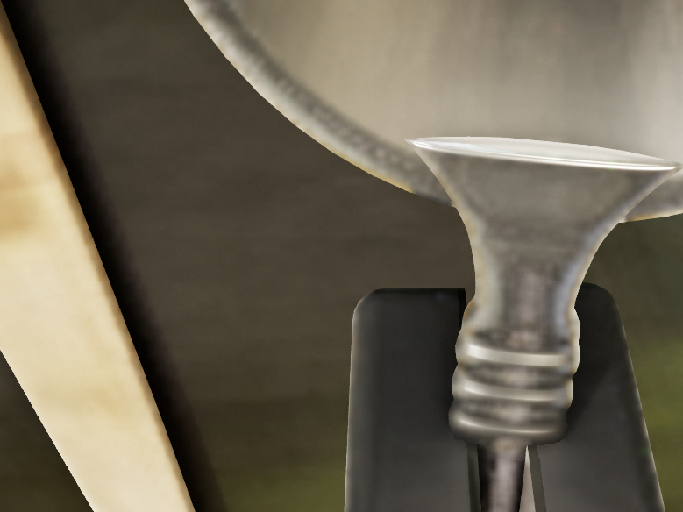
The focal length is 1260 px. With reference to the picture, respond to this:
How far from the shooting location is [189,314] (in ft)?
0.686

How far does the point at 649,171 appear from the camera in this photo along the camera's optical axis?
5.6 centimetres

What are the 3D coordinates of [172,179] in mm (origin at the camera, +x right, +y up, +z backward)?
(-25, 11, -187)

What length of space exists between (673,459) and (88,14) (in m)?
0.141

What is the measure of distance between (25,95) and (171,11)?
0.072 ft

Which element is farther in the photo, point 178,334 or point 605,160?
point 178,334

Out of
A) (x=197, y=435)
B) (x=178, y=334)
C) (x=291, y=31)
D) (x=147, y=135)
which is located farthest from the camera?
(x=197, y=435)

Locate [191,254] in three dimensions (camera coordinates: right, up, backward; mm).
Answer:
(-23, 0, -199)

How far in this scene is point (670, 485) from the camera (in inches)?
9.71

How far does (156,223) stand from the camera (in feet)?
0.635

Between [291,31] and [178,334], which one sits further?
[178,334]

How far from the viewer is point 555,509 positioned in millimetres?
61

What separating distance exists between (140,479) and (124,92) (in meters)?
0.083

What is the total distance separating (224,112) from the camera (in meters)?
0.177

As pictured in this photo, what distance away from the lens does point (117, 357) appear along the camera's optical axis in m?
0.204

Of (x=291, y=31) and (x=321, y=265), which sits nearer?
(x=291, y=31)

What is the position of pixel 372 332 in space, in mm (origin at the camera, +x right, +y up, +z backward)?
(2, -4, -73)

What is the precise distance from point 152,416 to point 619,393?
158 mm

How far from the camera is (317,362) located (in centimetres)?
21.8

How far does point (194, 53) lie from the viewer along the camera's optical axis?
0.557 feet

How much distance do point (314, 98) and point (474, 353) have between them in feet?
0.051

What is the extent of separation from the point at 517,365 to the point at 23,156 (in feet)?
0.407

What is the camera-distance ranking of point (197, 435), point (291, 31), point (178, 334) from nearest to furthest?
point (291, 31) < point (178, 334) < point (197, 435)
